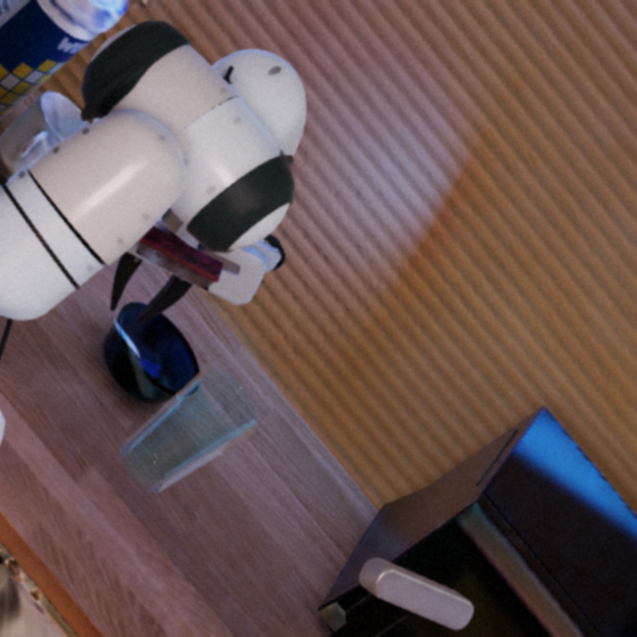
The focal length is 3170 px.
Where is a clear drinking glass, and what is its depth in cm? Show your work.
Pixel: (183, 441)
Opposite edges: (123, 468), (244, 391)
Size in the image = √((244 − 123)² + (468 − 391)²) = 143 px
Actual size ≈ 15.0 cm
Distance = focal length × actual size ÷ size in the image = 3170 × 15.0 ÷ 143 = 332.5 cm
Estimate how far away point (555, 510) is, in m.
3.46
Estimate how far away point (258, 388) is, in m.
3.65
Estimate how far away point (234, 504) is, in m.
3.46
